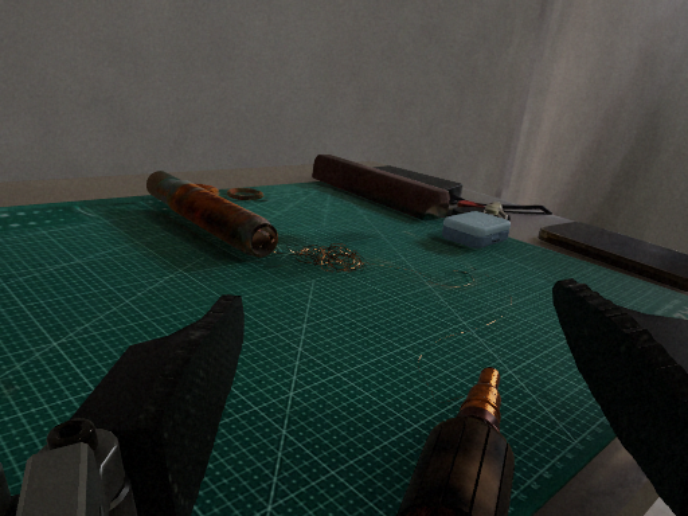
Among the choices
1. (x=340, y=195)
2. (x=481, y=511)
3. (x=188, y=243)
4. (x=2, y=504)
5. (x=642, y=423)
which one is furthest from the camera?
(x=340, y=195)

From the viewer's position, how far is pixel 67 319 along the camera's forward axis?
30.4 cm

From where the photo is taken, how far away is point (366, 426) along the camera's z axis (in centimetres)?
24.4

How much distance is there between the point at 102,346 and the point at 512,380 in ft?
0.685

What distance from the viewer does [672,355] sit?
0.087 metres

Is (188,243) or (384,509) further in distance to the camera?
(188,243)

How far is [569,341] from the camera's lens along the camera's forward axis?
11.8cm

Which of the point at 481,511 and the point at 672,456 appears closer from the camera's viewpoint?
the point at 672,456

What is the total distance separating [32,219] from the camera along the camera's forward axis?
0.450 meters

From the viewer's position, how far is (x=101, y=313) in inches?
12.37

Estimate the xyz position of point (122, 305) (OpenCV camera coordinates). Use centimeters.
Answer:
(-12.7, 2.7, 32.6)

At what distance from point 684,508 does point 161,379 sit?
76 mm

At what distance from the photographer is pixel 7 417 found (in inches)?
8.83

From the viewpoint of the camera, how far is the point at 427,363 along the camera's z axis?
30.2cm

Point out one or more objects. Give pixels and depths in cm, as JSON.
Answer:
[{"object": "long reddish-brown bar", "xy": [417, 198], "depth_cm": 58.3}, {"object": "black phone", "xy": [616, 249], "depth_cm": 52.4}, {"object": "copper-wound tube", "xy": [249, 230], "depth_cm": 41.0}, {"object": "pale blue earbud case", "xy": [469, 227], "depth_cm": 50.5}, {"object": "rotor", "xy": [457, 446], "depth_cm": 18.9}]

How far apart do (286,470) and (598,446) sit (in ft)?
0.452

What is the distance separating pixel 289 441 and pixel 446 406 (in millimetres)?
79

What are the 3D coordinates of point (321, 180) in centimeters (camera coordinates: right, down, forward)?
(-2.7, -9.5, 70.1)
